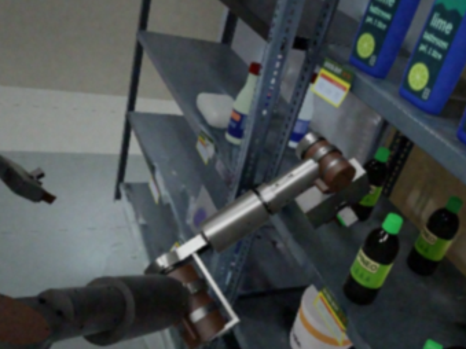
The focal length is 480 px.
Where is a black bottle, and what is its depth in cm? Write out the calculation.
Pixel: (421, 257)
Endpoints: (416, 273), (449, 211)
Span in the image = sqrt((449 - 416)^2 + (273 - 211)^2) = 70 px
Actual span: about 16.0 cm
Distance from the camera = focal length * actual span / span in the image = 480 * 16.0 / 70 = 109.7 cm
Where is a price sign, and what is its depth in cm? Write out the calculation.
Pixel: (333, 91)
Endpoints: (324, 98), (340, 66)
Span in the image = sqrt((340 - 324)^2 + (98 - 66)^2) = 36 px
Actual span: about 6.7 cm
Distance from the camera = focal length * actual span / span in the image = 480 * 6.7 / 36 = 89.3 cm
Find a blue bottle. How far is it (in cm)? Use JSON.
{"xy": [457, 22], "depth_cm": 73.7}
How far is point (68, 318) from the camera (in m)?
0.439
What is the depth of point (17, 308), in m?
0.408
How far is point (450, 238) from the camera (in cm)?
103.1
